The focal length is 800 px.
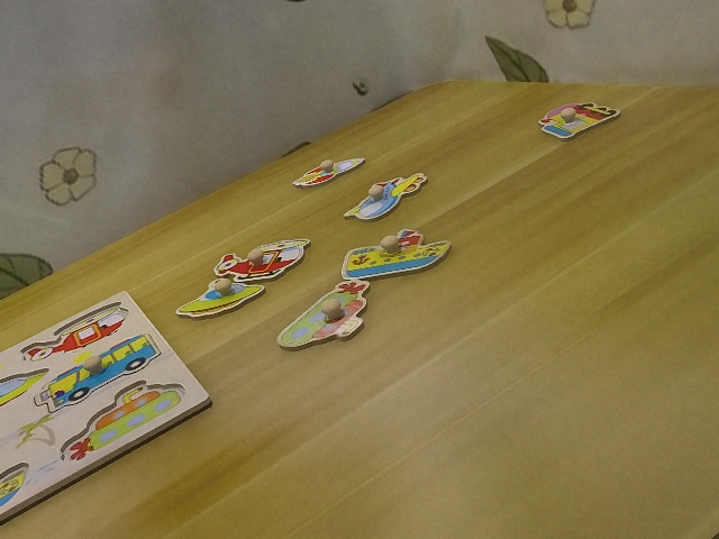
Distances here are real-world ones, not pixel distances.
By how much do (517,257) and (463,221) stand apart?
75mm

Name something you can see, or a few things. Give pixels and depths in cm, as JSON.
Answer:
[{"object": "white vehicle puzzle board", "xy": [79, 434], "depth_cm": 44.2}]

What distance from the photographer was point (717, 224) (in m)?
0.429

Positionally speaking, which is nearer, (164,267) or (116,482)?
(116,482)

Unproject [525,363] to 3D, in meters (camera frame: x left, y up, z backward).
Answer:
(-0.078, -0.044, -0.376)

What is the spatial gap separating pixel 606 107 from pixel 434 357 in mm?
318

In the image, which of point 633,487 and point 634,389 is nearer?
point 633,487

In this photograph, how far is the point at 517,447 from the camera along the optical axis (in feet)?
1.076

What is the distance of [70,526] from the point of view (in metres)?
0.380

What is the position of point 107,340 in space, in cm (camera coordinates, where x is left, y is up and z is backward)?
(16.9, -4.8, -53.9)

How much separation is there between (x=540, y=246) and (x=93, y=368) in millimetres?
282

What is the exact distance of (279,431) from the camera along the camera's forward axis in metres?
0.392

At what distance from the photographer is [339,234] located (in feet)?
1.918

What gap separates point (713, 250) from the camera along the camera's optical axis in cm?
40.7

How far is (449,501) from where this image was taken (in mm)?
314

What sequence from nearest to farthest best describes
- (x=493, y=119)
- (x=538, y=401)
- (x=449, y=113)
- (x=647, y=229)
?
(x=538, y=401)
(x=647, y=229)
(x=493, y=119)
(x=449, y=113)

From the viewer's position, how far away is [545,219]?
49.8 centimetres

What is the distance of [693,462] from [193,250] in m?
0.451
